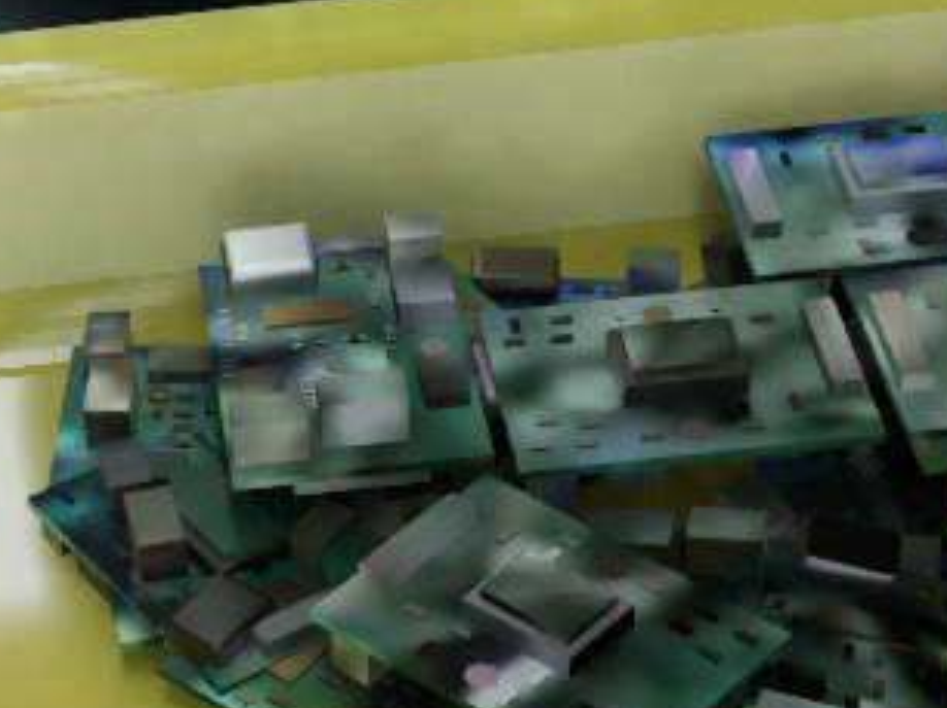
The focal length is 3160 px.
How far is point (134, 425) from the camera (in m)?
0.301
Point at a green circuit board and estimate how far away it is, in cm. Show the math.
Position in the image: (304, 326)
Edges: (213, 374), (463, 334)
Size in pixels = sqrt((463 - 213)^2 + (374 - 334)^2) = 253 px
Real size: about 2.3 cm
Depth = focal length * real size / size in pixels = 3160 * 2.3 / 253 = 28.7 cm
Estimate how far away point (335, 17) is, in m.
0.312
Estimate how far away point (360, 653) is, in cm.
26.1
